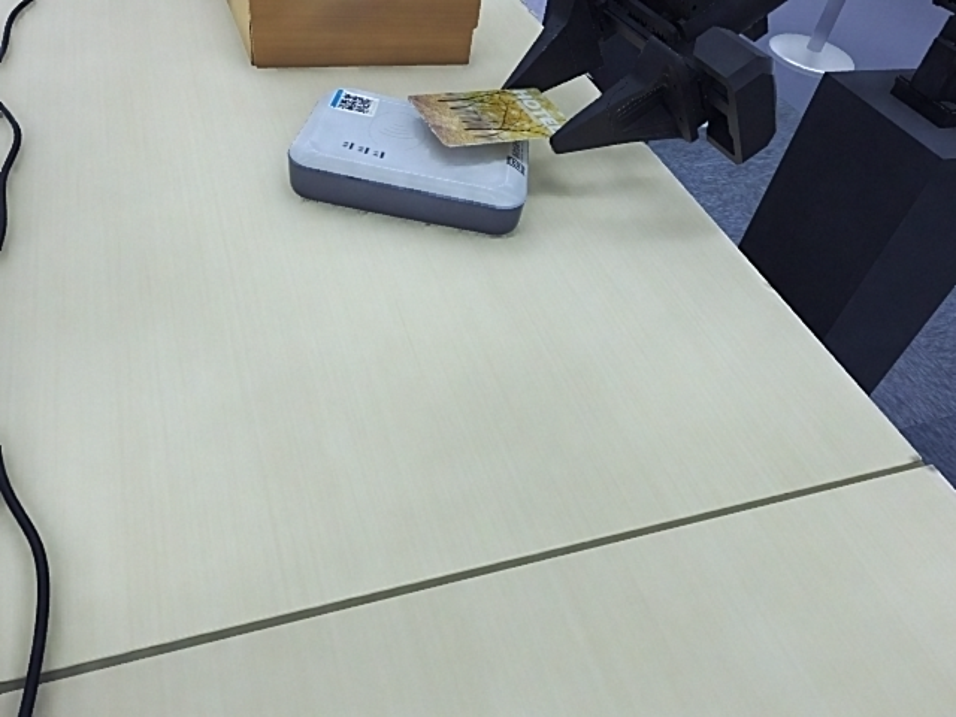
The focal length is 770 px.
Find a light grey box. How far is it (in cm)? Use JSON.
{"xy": [366, 147], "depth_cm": 41.0}
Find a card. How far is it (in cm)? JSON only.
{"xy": [481, 111], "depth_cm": 43.0}
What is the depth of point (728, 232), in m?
1.822
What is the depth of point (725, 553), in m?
0.297
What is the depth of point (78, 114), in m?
0.436
